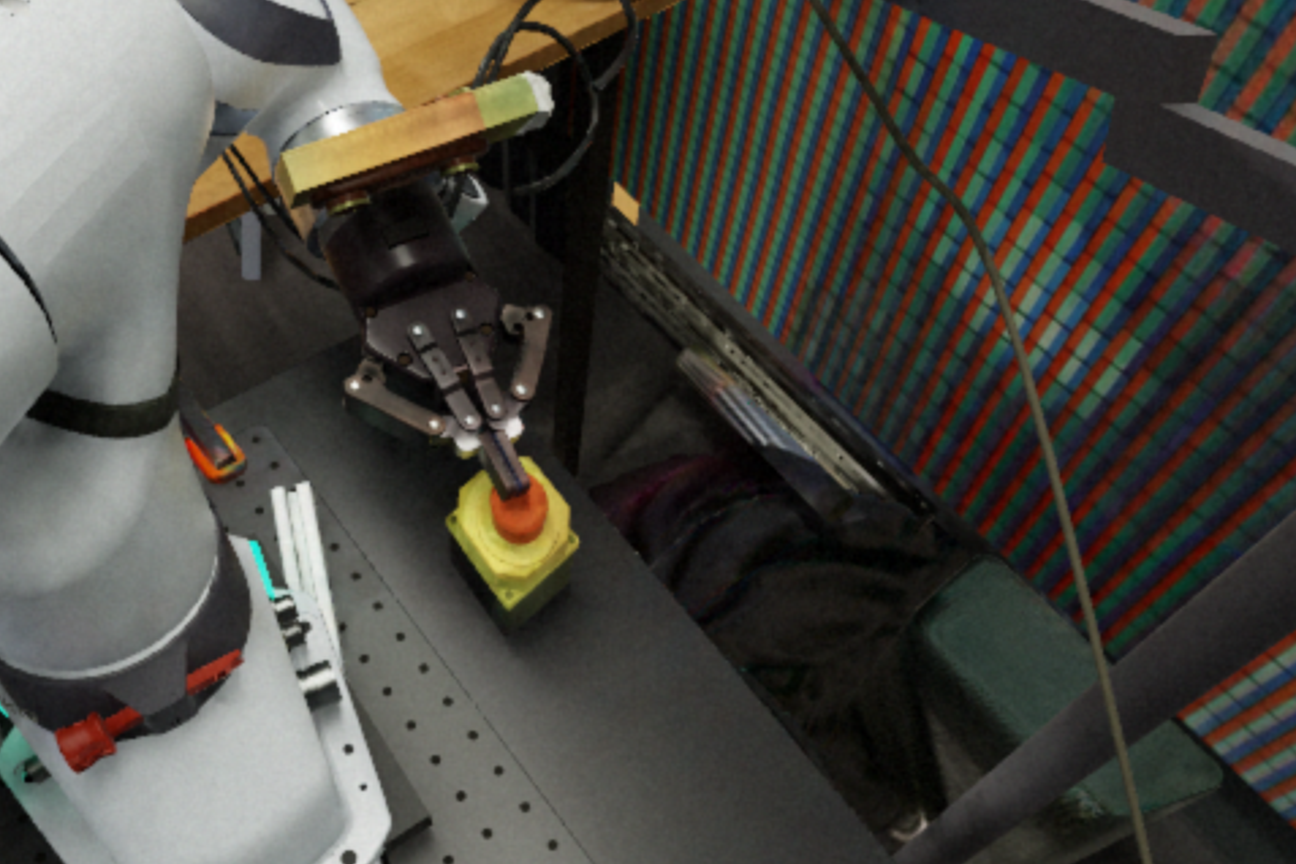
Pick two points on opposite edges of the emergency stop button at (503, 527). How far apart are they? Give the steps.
Actual span ≈ 8.9 cm
Opposite edges: (468, 480), (553, 595)
Span in the image = √((553 - 468)² + (595 - 480)²) = 143 px
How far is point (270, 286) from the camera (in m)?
1.957
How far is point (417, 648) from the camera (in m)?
0.663
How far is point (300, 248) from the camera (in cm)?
200.7
